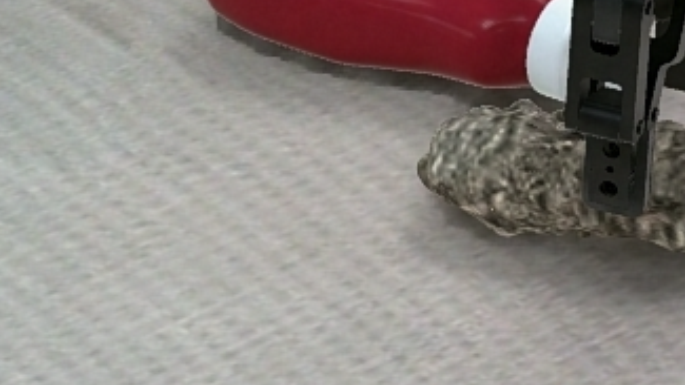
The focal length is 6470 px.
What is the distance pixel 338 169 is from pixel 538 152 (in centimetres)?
9.5

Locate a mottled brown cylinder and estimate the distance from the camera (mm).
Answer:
(506, 175), 2239 mm

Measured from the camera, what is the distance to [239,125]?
2329 mm

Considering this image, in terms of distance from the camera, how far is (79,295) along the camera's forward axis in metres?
2.25

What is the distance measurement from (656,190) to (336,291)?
11.7 cm

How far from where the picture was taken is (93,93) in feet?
7.72

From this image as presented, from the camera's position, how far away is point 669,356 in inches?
86.37

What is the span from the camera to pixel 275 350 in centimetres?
221.0

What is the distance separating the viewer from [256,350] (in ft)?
7.25

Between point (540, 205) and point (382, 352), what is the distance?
81mm

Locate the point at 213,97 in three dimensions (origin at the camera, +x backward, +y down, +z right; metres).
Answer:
(-2.346, -0.034, -0.047)

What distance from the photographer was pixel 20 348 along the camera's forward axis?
222.0 centimetres

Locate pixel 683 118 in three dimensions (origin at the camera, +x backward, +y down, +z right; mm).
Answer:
(-2316, -26, 122)

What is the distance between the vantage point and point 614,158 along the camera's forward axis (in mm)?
2178

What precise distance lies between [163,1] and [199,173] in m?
0.12
